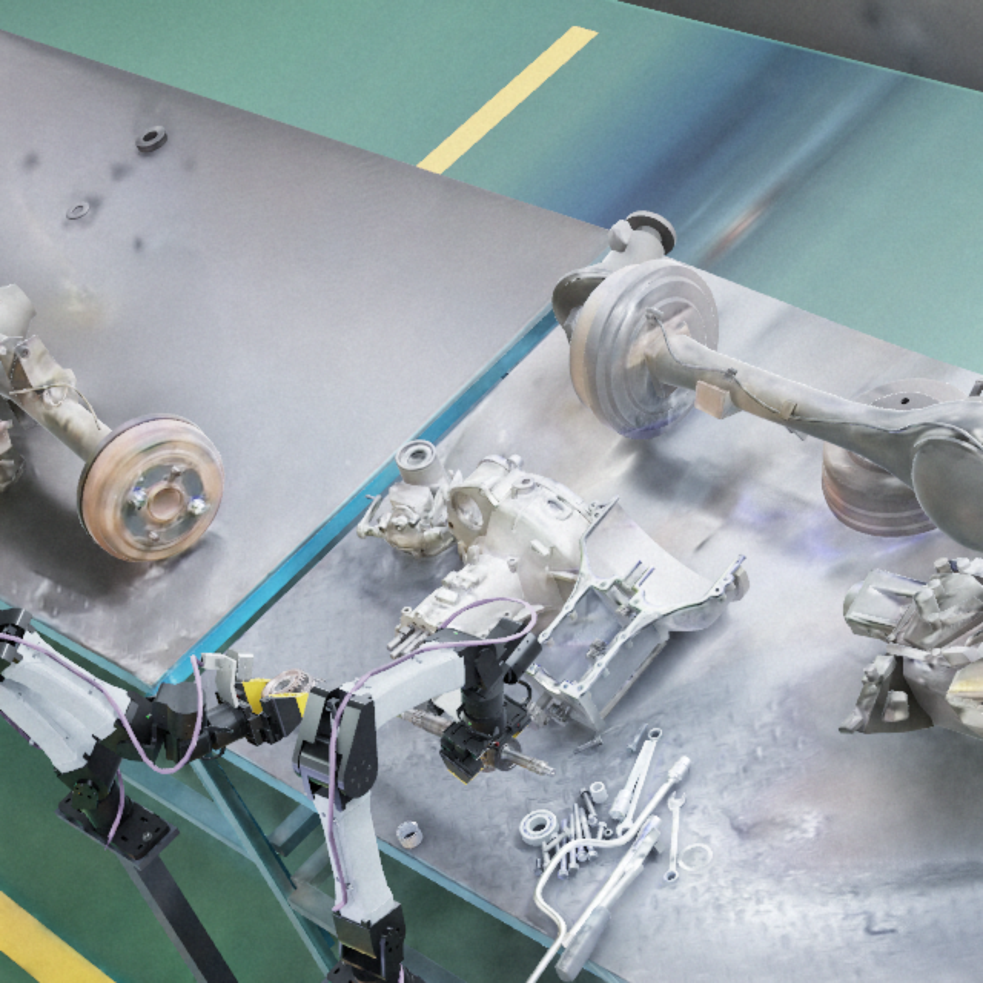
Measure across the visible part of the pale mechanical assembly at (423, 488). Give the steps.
Real size ≈ 15.8 cm
Edges: (400, 549), (437, 451)
Size in the image = √((437 − 400)² + (549 − 451)²) = 105 px
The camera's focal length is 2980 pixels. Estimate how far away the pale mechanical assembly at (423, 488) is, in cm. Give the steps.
Depth = focal length × real size ÷ size in the image = 2980 × 15.8 ÷ 105 = 448.4 cm
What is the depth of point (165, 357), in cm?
516.3
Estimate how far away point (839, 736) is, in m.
4.01
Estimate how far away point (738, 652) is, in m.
4.19
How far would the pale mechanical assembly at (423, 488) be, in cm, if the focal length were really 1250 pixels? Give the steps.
Depth = focal length × real size ÷ size in the image = 1250 × 15.8 ÷ 105 = 188.1 cm
